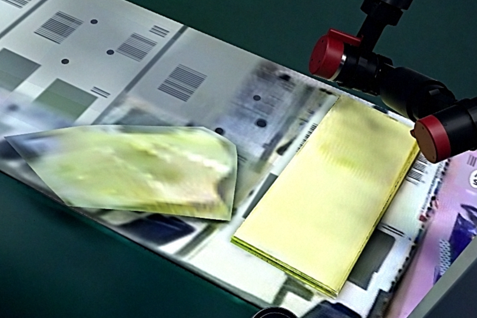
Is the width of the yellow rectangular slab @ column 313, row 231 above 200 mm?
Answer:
no
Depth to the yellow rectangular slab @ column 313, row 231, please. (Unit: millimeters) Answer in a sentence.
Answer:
The camera is separated from the yellow rectangular slab @ column 313, row 231 by 804 mm.
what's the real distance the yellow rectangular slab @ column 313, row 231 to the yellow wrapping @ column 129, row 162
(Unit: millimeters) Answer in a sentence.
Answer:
As the crow flies, the yellow rectangular slab @ column 313, row 231 to the yellow wrapping @ column 129, row 162 is 285 mm.
